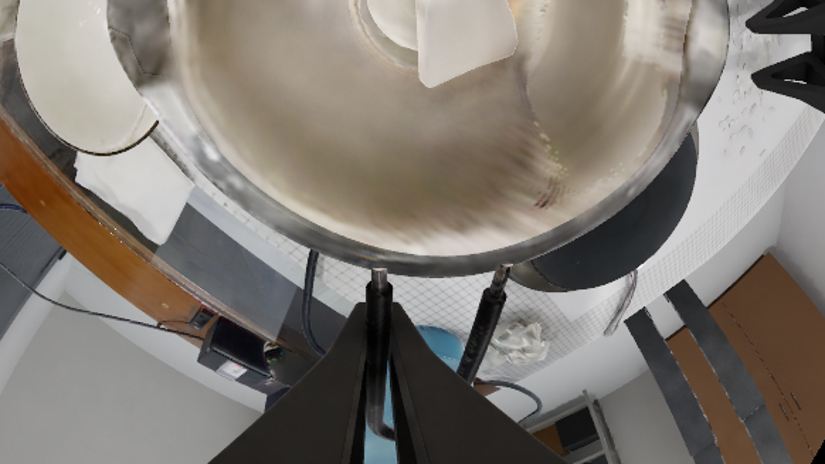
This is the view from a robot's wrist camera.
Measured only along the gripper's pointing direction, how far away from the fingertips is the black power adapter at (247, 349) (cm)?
Approx. 10.7 cm.
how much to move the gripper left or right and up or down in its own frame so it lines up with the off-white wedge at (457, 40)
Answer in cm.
2.2 cm right, 8.1 cm up.
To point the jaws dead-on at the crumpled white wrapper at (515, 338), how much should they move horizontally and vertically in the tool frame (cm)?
11.7 cm right, 14.2 cm down.
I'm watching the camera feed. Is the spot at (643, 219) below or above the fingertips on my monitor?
Above.
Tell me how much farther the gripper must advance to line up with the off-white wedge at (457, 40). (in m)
Approx. 0.013 m.
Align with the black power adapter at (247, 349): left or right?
Left.
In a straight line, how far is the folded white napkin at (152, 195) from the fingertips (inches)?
Approx. 7.3 in.
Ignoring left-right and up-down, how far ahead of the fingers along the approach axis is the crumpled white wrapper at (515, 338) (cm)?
Approx. 10.5 cm.
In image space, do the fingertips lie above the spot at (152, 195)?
No.
